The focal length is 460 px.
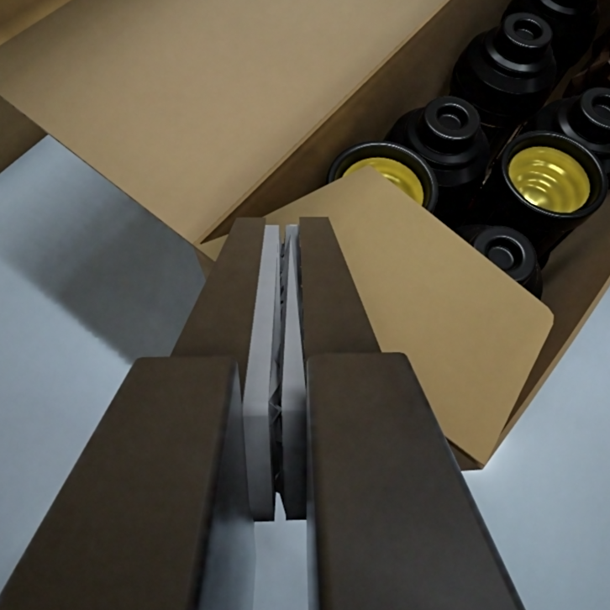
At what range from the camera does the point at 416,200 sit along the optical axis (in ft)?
0.478

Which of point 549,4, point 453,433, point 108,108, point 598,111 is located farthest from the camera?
point 549,4

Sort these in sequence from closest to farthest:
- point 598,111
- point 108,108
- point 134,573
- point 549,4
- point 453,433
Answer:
1. point 134,573
2. point 453,433
3. point 108,108
4. point 598,111
5. point 549,4

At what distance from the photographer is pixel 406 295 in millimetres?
102

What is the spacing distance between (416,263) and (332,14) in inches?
3.38

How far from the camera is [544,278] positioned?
16.9 centimetres

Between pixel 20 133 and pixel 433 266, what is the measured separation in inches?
8.19

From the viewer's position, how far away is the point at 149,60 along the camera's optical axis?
12.5 centimetres

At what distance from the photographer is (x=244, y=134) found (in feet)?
0.390

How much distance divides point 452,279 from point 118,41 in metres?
0.111

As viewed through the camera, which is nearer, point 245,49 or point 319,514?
point 319,514

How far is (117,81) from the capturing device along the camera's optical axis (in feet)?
0.401

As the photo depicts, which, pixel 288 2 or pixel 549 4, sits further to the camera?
pixel 549 4

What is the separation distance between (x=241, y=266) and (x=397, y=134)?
0.125m

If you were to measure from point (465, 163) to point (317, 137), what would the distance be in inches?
2.25

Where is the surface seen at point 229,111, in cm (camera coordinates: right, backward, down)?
(-2.0, -12.1, -5.1)

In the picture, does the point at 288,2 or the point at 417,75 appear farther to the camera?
the point at 417,75

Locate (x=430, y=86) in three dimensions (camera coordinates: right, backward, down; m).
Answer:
(0.051, -0.185, -0.088)

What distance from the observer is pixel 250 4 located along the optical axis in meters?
0.136

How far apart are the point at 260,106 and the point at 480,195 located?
0.083 m

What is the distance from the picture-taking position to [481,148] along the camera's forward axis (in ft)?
0.508

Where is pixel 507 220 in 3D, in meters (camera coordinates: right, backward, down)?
(0.065, -0.148, -0.027)

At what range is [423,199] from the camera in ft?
0.478
